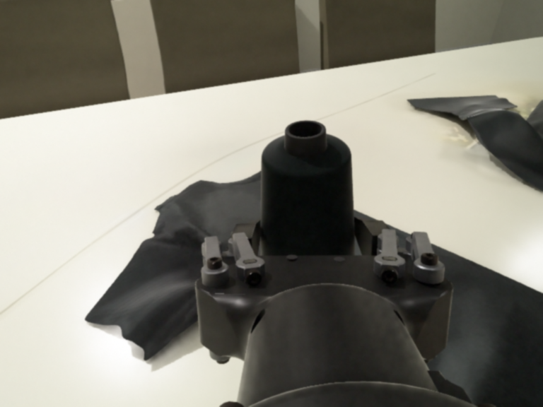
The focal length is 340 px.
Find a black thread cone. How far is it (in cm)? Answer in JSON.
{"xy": [312, 160], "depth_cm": 17.7}
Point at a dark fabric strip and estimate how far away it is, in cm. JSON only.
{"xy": [493, 129], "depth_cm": 53.2}
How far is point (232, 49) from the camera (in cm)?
111.4
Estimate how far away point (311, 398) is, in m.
0.045
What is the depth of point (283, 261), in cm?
14.1
